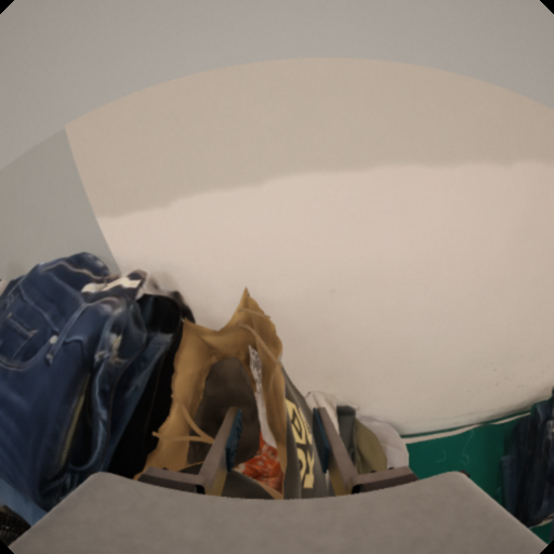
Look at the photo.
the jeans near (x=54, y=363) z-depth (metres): 0.137
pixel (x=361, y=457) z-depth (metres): 0.336
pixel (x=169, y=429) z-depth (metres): 0.170
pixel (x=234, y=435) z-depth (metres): 0.135
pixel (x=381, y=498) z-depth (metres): 0.061
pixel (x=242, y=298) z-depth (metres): 0.247
